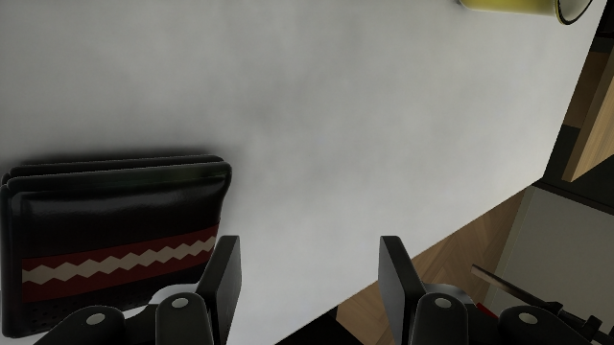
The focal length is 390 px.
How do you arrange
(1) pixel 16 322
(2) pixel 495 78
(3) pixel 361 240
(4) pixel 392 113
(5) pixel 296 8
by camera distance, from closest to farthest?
(1) pixel 16 322
(5) pixel 296 8
(4) pixel 392 113
(3) pixel 361 240
(2) pixel 495 78

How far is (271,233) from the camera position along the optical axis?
11.74 inches

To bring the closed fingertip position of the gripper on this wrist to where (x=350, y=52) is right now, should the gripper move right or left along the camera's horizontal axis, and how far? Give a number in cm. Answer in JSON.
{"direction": "right", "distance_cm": 3.0}

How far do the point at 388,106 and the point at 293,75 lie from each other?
0.11 metres

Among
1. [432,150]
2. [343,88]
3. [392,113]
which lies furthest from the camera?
[432,150]

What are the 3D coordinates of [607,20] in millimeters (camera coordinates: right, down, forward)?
(1192, -603, 1547)

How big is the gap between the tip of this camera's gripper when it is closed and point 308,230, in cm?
18.1

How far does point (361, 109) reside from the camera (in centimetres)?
31.4

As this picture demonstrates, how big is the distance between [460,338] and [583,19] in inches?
26.23

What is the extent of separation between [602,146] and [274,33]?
58.32 inches

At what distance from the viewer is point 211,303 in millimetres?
105

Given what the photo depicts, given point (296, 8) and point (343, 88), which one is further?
point (343, 88)

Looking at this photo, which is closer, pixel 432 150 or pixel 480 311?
pixel 480 311

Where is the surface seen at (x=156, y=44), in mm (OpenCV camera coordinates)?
(-74, -63, 192)

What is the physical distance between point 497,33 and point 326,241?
288mm

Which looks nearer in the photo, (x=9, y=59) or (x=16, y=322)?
(x=9, y=59)

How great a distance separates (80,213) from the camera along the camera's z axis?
0.17 meters

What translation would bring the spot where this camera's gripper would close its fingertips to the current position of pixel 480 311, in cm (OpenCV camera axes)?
(4.4, 0.5, -4.5)

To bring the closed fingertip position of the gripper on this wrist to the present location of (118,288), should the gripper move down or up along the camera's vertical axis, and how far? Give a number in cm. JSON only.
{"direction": "down", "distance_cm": 2.8}

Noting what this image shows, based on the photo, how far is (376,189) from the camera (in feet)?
1.23

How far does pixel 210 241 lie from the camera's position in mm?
225

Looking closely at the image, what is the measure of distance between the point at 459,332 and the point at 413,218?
1.224 ft

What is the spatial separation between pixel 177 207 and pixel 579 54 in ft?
2.24

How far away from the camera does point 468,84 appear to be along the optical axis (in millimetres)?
416

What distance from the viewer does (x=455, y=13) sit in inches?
13.81

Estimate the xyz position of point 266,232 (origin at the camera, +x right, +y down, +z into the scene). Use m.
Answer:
(-0.031, 0.045, 0.294)

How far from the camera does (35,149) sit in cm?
17.5
